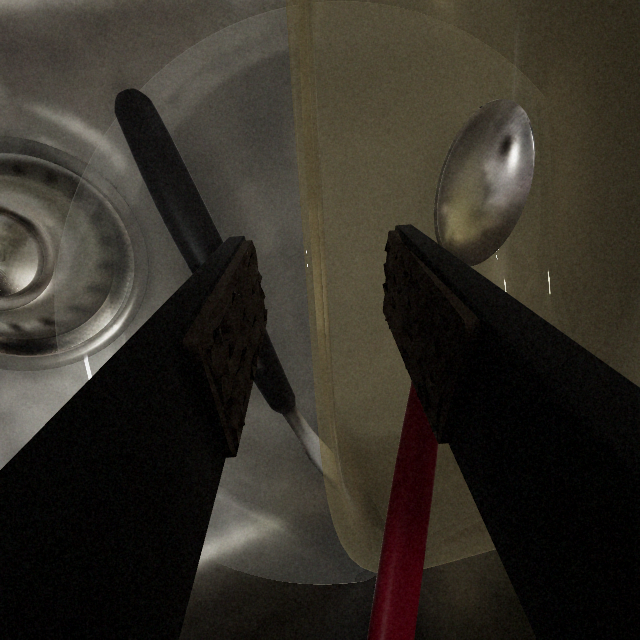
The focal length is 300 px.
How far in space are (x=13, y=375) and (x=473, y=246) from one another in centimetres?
18.8

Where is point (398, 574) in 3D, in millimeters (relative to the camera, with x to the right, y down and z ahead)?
(23, 74, 89)

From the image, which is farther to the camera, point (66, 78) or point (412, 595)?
point (66, 78)

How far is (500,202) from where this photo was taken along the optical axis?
12.1 centimetres

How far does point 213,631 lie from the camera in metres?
0.127

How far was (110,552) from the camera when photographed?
2.4 cm

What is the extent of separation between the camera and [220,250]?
6.8cm

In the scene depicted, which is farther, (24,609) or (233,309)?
(233,309)

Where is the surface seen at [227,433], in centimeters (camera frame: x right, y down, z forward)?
(-1.5, 1.8, 4.8)

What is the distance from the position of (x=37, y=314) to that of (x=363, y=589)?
0.164 meters

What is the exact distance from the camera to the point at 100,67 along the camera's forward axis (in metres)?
0.112

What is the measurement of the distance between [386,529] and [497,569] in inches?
2.66

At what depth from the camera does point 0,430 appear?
12.0cm

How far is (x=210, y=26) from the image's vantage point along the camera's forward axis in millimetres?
117

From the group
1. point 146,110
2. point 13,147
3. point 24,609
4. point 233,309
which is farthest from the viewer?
point 13,147

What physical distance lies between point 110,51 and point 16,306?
0.319 ft

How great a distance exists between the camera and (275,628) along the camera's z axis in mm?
124

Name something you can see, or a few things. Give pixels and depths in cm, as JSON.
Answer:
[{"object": "red handled spoon", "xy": [474, 207], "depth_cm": 12.1}, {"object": "black handled knife", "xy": [194, 240], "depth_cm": 9.4}, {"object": "sink drain strainer", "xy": [54, 157], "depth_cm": 11.1}]
